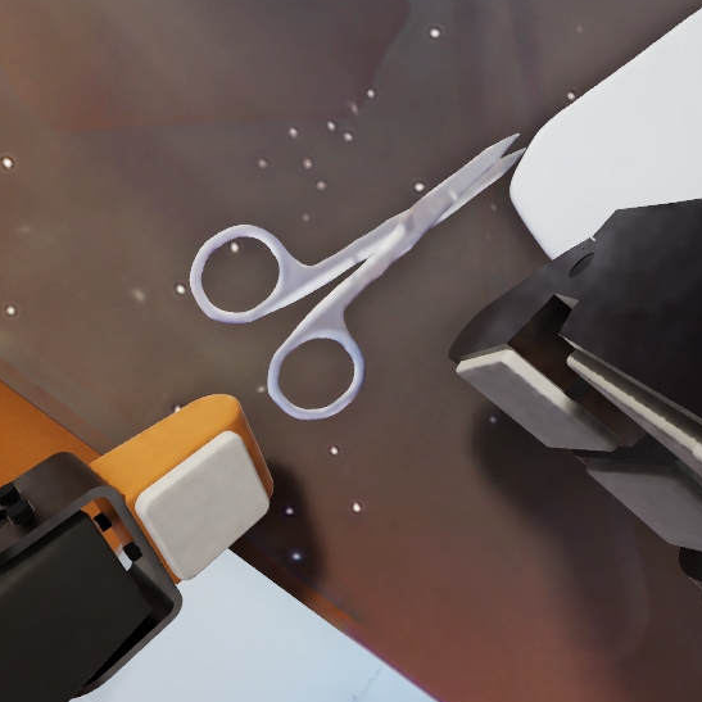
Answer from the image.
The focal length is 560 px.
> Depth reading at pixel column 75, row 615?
~9.6 centimeters
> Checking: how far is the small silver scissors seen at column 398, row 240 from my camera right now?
~15.0 centimeters
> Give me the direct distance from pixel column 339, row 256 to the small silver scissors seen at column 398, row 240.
~1.6 centimeters
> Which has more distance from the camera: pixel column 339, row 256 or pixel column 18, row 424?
pixel column 18, row 424
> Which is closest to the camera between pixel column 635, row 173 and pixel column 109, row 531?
pixel column 635, row 173
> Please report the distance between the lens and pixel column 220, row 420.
~11.4 centimeters
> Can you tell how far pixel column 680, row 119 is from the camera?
~15.2 centimeters
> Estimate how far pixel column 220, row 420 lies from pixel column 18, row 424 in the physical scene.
~74.3 centimeters
